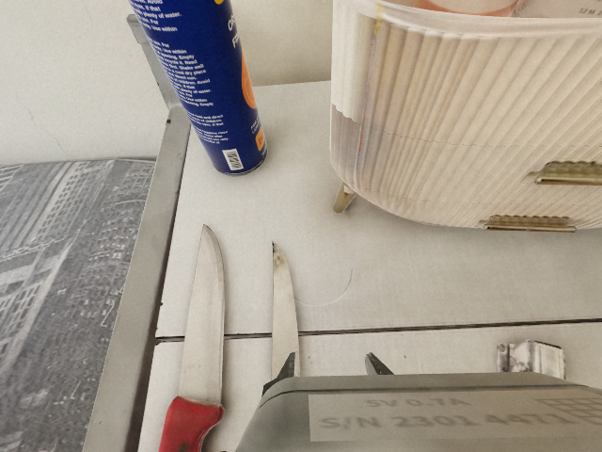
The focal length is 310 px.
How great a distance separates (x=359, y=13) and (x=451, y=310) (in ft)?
0.673

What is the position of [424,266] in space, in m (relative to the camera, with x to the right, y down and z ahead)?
(0.099, 0.032, 0.248)

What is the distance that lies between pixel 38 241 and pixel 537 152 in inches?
20.87

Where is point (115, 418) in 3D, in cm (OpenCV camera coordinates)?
(-13.6, 14.1, 22.7)

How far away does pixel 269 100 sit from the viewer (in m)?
0.341

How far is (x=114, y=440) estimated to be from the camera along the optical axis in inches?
8.69

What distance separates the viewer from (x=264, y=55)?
1.141 ft

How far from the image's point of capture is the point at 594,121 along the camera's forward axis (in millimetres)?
127

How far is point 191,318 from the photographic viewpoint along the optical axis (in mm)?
236

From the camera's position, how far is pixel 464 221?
0.701 feet

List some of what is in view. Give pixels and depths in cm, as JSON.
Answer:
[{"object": "blue spray can", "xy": [202, 49], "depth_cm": 18.8}, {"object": "purple handled knife", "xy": [291, 345], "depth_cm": 22.3}, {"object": "red handled knife", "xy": [203, 324], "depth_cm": 23.4}]

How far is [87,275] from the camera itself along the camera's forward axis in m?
0.381

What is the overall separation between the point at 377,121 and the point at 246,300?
0.166 m

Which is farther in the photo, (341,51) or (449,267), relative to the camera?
(449,267)

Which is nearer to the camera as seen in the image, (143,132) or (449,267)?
(449,267)

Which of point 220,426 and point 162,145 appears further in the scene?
point 162,145

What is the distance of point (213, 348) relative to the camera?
225 millimetres

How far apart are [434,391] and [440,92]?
0.123m
